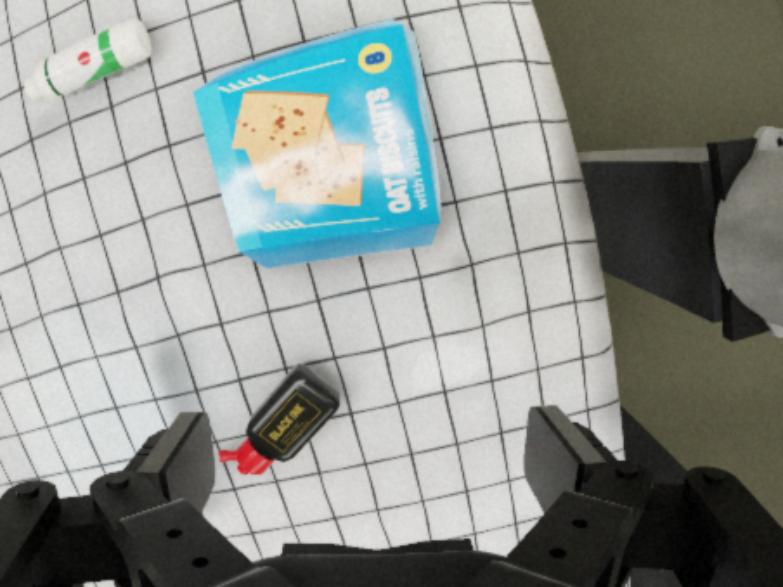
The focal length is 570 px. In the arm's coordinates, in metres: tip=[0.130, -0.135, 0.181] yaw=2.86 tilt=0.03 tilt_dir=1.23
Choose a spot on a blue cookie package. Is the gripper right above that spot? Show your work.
Blue cookie package: at (364, 142)
Going straight down, the gripper lands at: (361, 269)
Error right in the picture ≈ 0.003 m
Error up in the picture ≈ 0.089 m
Picture right, in the arm's axes = (cos(yaw), sin(yaw)) = (cos(2.86), sin(2.86)) = (-0.961, 0.278)
Picture up, in the arm's axes = (-sin(yaw), cos(yaw)) = (-0.278, -0.961)
Move = error right · picture right + error up · picture up = 0.003 · (-0.961, 0.278) + 0.089 · (-0.278, -0.961) = (-0.028, -0.085) m
Target = tip + move = (0.130, -0.135) + (-0.028, -0.085) = (0.102, -0.220) m
Length of the move = √((-0.028)² + (-0.085)²) = 0.089 m
Lined up (within 0.02 m)? 0.089 ≥ 0.02, so no
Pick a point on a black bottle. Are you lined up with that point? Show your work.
Black bottle: at (269, 435)
Going straight down, the gripper lands at: (361, 269)
Error right in the picture ≈ -0.071 m
Error up in the picture ≈ -0.118 m
Picture right, in the arm's axes = (cos(yaw), sin(yaw)) = (cos(2.86), sin(2.86)) = (-0.961, 0.278)
Picture up, in the arm's axes = (-sin(yaw), cos(yaw)) = (-0.278, -0.961)
Move = error right · picture right + error up · picture up = -0.071 · (-0.961, 0.278) + (-0.118) · (-0.278, -0.961) = (0.101, 0.094) m
Target = tip + move = (0.130, -0.135) + (0.101, 0.094) = (0.231, -0.041) m
Length of the move = √(0.101² + 0.094²) = 0.138 m
Lined up (within 0.02 m)? 0.138 ≥ 0.02, so no
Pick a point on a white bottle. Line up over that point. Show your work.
White bottle: at (75, 61)
Going straight down, the gripper lands at: (361, 269)
Error right in the picture ≈ -0.201 m
Error up in the picture ≈ 0.166 m
Picture right, in the arm's axes = (cos(yaw), sin(yaw)) = (cos(2.86), sin(2.86)) = (-0.961, 0.278)
Picture up, in the arm's axes = (-sin(yaw), cos(yaw)) = (-0.278, -0.961)
Move = error right · picture right + error up · picture up = -0.201 · (-0.961, 0.278) + 0.166 · (-0.278, -0.961) = (0.147, -0.215) m
Target = tip + move = (0.130, -0.135) + (0.147, -0.215) = (0.277, -0.350) m
Length of the move = √(0.147² + (-0.215)²) = 0.260 m
Already lined up (within 0.02 m)? 0.260 ≥ 0.02, so no
